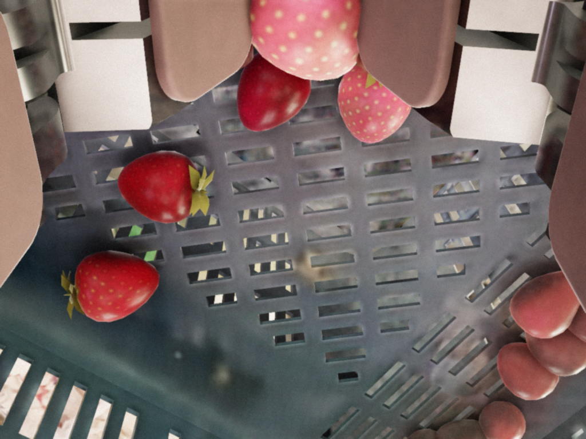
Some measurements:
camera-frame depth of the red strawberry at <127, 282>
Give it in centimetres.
28.4 cm.
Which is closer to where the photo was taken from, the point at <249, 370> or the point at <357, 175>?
The point at <357, 175>.
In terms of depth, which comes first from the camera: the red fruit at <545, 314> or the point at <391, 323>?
The red fruit at <545, 314>.
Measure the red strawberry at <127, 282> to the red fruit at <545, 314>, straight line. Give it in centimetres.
18.7 cm.
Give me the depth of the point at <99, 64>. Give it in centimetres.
10.1 cm.
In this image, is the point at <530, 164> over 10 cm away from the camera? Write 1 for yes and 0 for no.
1
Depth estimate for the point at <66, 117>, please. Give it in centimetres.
10.5 cm.
